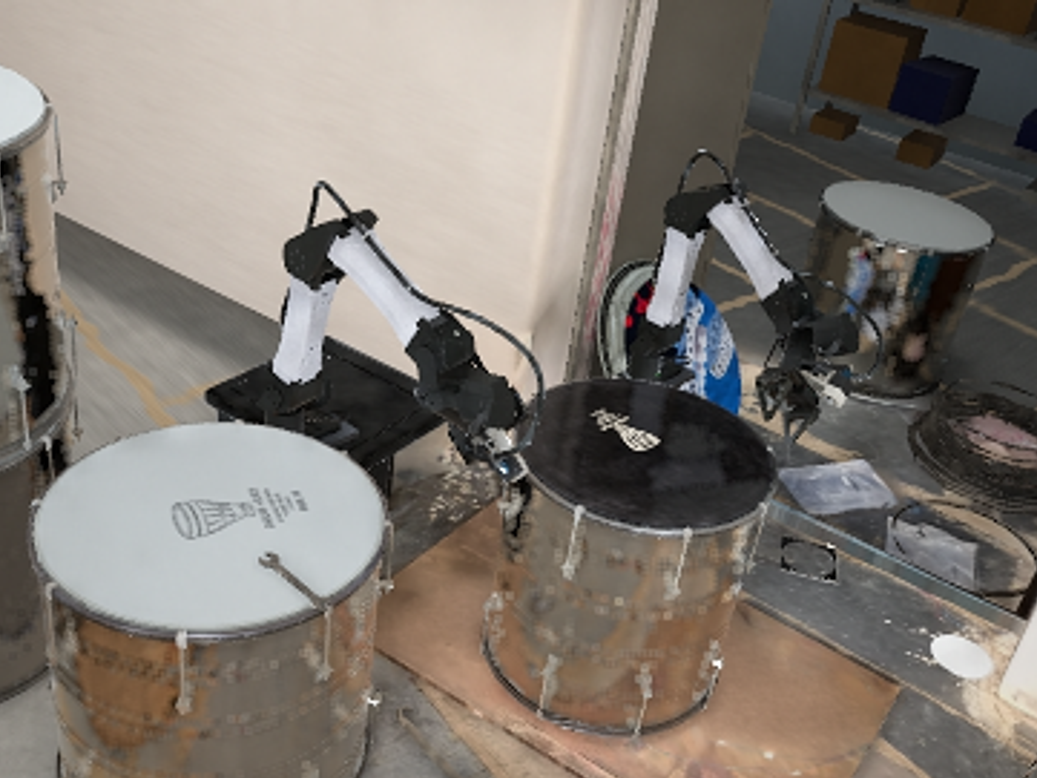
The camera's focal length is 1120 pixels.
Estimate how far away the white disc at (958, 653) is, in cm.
210.2
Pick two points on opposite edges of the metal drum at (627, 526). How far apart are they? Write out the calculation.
True span ≈ 60.8 cm
Edges: (564, 728), (672, 387)
Apparent span = √((672 - 564)² + (728 - 387)²) = 358 px
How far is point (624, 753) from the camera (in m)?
1.844
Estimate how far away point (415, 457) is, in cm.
248.7
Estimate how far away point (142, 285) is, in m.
2.969
